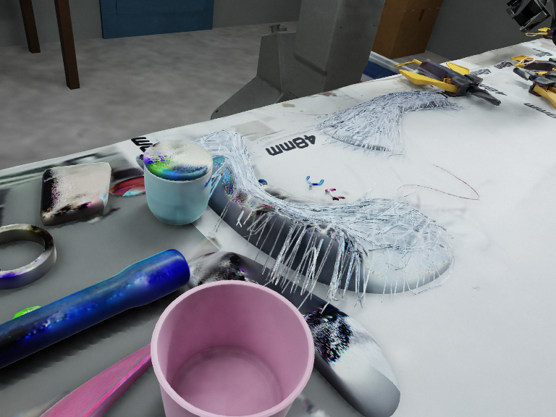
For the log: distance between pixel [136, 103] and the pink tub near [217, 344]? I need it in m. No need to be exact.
2.1 meters
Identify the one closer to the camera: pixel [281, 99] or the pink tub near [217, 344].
the pink tub near [217, 344]
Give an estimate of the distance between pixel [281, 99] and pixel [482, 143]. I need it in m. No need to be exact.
0.8 meters
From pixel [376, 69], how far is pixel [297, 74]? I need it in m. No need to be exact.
1.0 meters
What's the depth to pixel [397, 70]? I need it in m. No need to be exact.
2.1 meters
